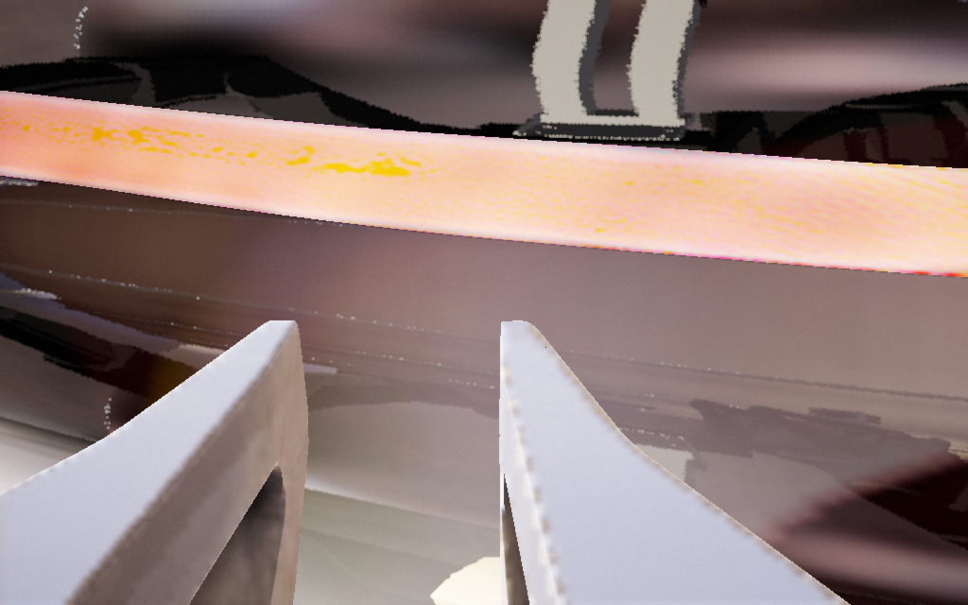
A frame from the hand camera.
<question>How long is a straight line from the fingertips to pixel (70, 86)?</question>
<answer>234 mm</answer>
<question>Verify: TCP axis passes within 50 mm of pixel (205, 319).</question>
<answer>no</answer>
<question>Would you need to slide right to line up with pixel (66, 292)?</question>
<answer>no</answer>
